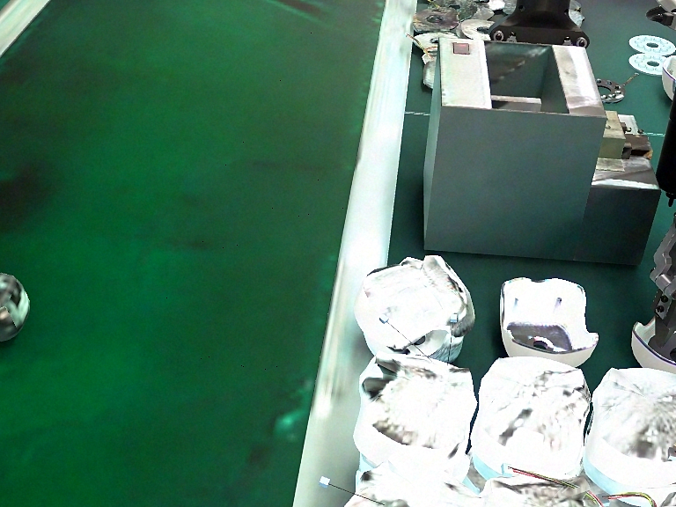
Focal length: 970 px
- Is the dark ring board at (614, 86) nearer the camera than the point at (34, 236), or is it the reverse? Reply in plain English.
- That's the point at (34, 236).
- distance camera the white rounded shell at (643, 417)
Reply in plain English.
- Its depth is about 564 mm.
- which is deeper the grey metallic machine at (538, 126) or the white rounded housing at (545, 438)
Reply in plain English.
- The grey metallic machine.
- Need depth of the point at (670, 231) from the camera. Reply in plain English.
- Close to 660 mm.
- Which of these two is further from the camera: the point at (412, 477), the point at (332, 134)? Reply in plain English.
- I think the point at (332, 134).
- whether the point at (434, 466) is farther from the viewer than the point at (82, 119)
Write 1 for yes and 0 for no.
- 0
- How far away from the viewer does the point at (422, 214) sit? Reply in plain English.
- It's about 905 mm away.
